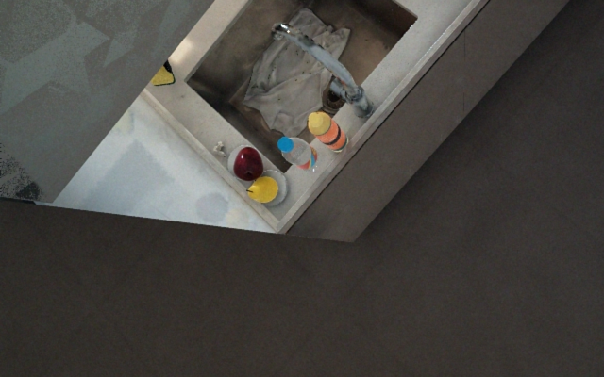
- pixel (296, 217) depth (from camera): 1.23 m
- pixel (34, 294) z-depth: 2.46 m
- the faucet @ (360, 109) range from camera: 1.17 m
